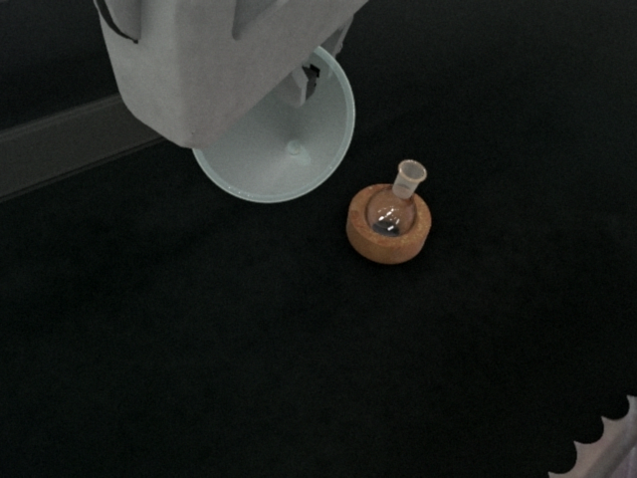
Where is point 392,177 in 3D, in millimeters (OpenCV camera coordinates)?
(83, -68, 510)

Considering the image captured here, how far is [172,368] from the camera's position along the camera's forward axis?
372 millimetres

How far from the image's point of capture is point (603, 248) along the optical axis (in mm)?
465

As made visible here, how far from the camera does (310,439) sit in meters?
0.34

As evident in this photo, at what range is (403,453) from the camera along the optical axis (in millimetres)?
343

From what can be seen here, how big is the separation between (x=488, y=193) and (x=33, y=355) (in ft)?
1.52

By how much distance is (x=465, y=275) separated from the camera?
0.44m

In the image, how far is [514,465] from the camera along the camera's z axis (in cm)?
34.2

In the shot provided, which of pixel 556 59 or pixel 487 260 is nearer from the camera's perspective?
pixel 487 260

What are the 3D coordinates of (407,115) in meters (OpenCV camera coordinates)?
(0.112, -0.156, 0.575)

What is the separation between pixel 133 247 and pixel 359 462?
11.04 inches

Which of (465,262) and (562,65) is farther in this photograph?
(562,65)

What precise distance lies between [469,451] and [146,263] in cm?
32.0

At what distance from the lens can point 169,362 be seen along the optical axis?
0.38m

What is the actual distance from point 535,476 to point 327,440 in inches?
6.13

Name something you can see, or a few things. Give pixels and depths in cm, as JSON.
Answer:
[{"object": "round bottom flask", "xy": [390, 201], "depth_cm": 41.2}]

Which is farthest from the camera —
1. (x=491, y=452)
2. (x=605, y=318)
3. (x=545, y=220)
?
(x=545, y=220)

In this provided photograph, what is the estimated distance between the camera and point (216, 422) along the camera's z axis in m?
0.35
